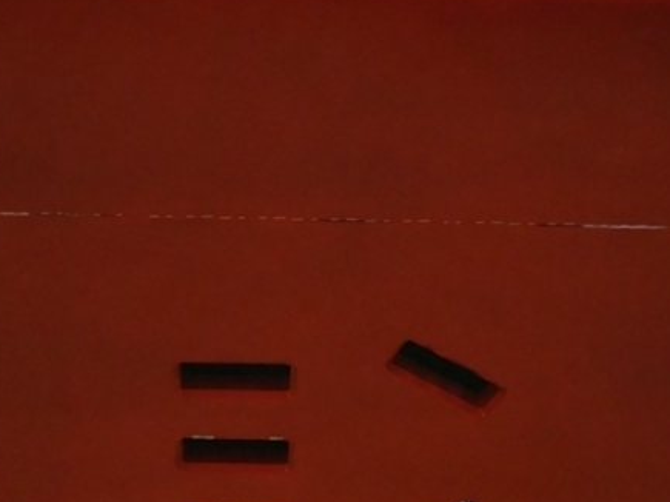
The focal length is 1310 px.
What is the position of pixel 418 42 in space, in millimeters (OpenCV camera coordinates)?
(5, -12, 76)

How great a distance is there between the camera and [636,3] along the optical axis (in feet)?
0.246

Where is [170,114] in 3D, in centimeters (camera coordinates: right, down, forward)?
(-1.0, -0.8, 7.8)

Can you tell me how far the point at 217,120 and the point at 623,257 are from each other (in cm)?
2.7

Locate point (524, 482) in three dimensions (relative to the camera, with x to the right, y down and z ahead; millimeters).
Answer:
(13, 16, 92)

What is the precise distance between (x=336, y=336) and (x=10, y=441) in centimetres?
2.4

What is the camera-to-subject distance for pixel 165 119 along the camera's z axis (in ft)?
0.255

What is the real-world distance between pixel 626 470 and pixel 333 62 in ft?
0.121

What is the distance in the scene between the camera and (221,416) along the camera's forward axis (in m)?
0.089

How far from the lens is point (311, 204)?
81mm

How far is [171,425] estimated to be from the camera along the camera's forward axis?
0.089 metres

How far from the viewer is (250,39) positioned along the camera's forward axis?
0.248 ft

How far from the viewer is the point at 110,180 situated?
80 mm

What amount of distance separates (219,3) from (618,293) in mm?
31

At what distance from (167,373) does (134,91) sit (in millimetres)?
20

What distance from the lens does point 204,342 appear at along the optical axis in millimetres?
86

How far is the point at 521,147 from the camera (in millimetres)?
79
